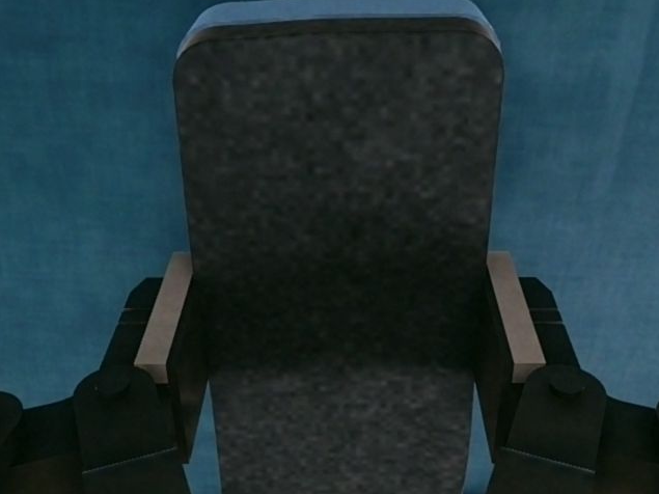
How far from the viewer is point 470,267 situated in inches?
5.91

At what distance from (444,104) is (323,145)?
2.1cm

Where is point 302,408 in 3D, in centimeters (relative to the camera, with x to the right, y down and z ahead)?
(-0.5, 3.3, 16.8)

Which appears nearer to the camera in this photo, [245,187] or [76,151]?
[245,187]

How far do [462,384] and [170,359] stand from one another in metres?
0.061

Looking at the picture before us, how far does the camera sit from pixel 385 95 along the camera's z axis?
0.133 metres

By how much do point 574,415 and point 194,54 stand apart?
0.079m

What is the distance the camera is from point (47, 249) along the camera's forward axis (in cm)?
21.2

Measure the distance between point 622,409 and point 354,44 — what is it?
7.0 centimetres

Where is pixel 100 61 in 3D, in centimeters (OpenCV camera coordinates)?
(-5.1, -4.1, 18.6)

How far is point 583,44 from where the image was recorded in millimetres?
183

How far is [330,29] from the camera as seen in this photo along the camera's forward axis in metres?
0.130

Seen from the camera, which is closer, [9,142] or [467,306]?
[467,306]

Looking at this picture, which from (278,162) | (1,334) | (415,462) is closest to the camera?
(278,162)

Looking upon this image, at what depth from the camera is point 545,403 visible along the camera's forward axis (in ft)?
0.398

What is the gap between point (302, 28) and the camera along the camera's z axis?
0.131 metres

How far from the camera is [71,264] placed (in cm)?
21.4

